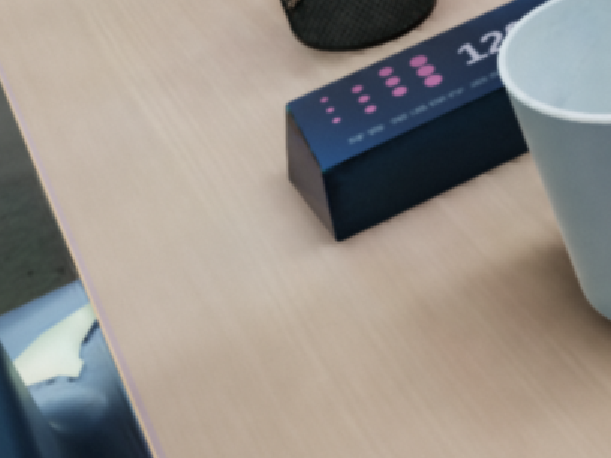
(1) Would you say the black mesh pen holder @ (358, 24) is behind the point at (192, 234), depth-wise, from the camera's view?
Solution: yep
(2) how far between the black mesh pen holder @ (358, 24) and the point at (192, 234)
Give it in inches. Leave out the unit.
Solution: 6.5
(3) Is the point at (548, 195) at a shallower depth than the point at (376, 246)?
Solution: yep
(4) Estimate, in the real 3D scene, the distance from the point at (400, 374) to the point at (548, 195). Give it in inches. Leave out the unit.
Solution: 3.3
